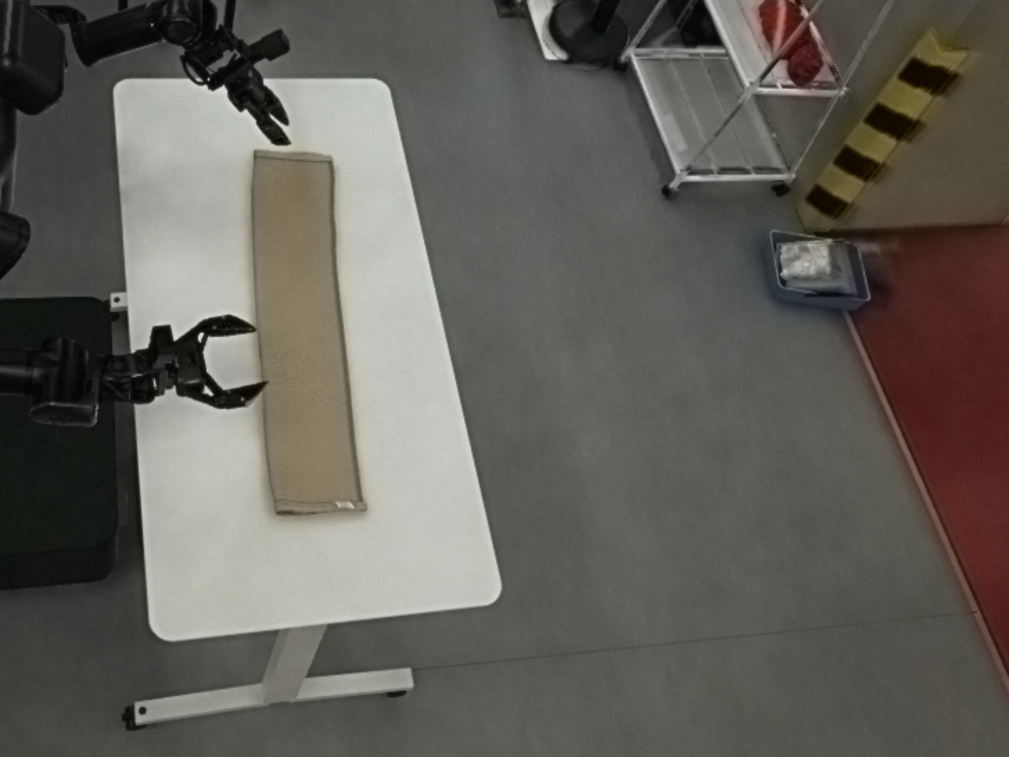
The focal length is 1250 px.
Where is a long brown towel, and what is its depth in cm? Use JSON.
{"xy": [302, 359], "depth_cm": 231.4}
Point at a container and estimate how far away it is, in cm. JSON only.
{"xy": [846, 283], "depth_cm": 363.6}
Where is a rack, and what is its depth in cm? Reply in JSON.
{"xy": [702, 100], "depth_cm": 400.5}
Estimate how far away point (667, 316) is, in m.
3.574
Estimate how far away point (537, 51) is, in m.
4.099
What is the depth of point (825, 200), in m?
3.761
